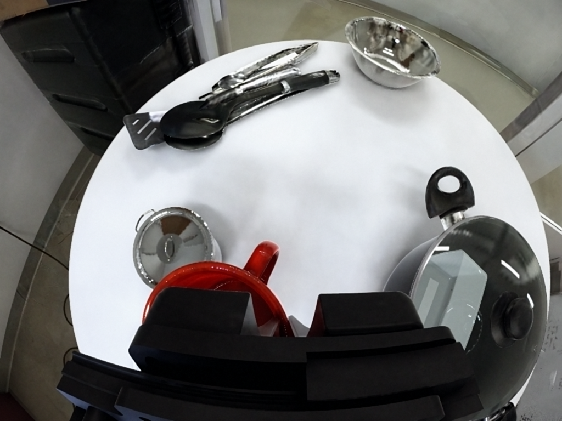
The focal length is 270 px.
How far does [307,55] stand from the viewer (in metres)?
0.476

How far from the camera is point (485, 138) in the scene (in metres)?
0.442

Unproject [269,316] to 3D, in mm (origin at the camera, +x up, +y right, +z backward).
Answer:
(-88, -10, -211)

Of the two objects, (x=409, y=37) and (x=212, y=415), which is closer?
(x=212, y=415)

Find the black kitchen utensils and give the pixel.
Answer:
[184,114]

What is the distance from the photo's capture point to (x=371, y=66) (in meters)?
0.410

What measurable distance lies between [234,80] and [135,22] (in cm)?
36.3

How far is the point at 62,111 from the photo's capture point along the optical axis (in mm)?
757

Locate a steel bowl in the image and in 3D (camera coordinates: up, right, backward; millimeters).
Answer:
[393,52], at (352, 251, -487)

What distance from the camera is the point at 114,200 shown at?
36.7 cm

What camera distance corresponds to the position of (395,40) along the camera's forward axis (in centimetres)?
47.0

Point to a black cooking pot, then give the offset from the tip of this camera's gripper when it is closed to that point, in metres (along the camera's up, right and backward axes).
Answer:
[447,208], offset (0.070, 0.188, -0.111)

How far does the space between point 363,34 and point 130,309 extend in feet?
2.156

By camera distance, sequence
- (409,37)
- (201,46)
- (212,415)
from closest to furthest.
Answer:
(212,415) < (409,37) < (201,46)

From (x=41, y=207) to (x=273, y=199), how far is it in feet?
4.296

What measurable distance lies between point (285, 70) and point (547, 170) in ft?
3.122

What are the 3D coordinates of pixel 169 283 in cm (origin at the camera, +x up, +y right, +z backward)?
(-4.4, -6.6, -14.6)

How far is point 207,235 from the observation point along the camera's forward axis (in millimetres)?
285

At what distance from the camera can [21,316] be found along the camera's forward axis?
34.82 inches

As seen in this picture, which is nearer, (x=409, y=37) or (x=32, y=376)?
(x=409, y=37)

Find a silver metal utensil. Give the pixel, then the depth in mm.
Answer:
[228,82], 429 mm
